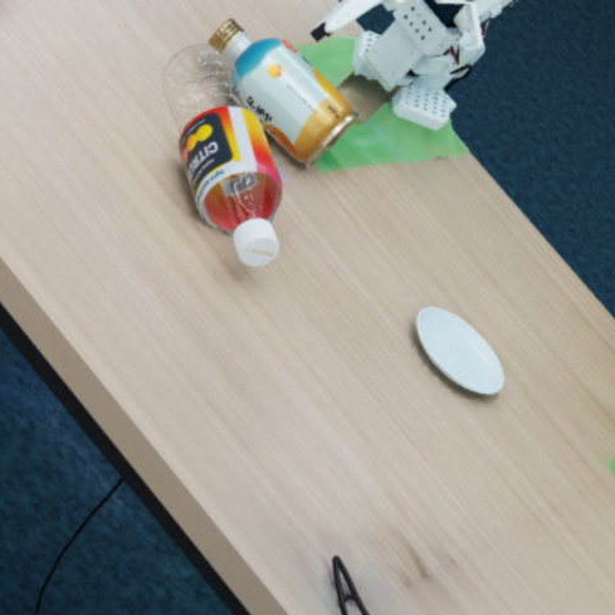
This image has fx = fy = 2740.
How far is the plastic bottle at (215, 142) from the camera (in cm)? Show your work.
Real size ≈ 6.8 cm
Edges: (179, 154), (262, 127)
Apparent size = sqrt((262 - 179)^2 + (154 - 127)^2) = 87 px
Depth = focal length * real size / apparent size = 2740 * 6.8 / 87 = 214.2 cm
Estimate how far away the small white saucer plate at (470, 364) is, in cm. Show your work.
Real size ≈ 8.9 cm
Edges: (419, 311), (498, 390)
Apparent size = sqrt((498 - 419)^2 + (390 - 311)^2) = 112 px
Depth = focal length * real size / apparent size = 2740 * 8.9 / 112 = 217.7 cm
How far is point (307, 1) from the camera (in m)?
2.489
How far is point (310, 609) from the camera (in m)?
1.845
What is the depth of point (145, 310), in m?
1.968
